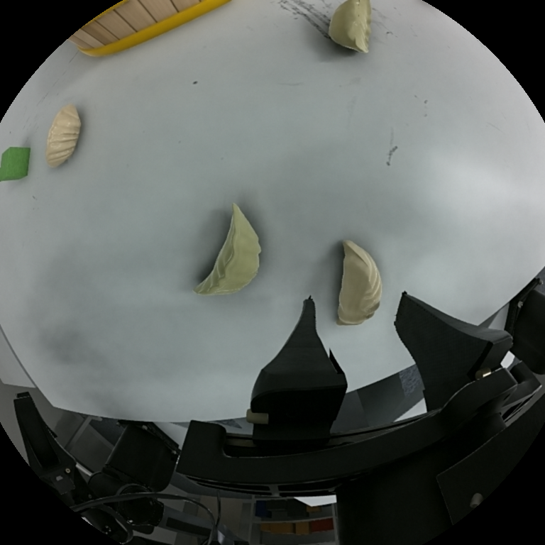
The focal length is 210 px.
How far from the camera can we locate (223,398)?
6.88 inches

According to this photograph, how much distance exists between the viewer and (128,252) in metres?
0.13

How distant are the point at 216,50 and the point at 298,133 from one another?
0.298 ft

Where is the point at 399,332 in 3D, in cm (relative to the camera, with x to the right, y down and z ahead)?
(7.7, 3.6, 11.1)

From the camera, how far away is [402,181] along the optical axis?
113mm

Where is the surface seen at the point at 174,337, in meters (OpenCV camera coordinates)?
(-0.078, 0.052, 0.154)

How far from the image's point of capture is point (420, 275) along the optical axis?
132 mm

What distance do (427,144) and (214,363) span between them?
0.765 ft

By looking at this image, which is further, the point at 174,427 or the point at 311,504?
the point at 311,504

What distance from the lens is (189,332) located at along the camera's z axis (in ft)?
0.50

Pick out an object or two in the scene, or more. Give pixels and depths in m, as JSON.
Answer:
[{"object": "beige dumpling", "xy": [368, 286], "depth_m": 0.108}, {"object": "light green dumpling", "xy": [233, 260], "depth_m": 0.102}]

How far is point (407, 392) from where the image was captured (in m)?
1.18

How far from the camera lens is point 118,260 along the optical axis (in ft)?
0.45

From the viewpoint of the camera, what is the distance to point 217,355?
15.7 centimetres

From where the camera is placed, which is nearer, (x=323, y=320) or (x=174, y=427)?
(x=323, y=320)

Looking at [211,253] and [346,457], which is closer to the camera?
[346,457]

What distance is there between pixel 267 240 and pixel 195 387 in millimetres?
151

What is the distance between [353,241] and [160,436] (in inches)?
13.82
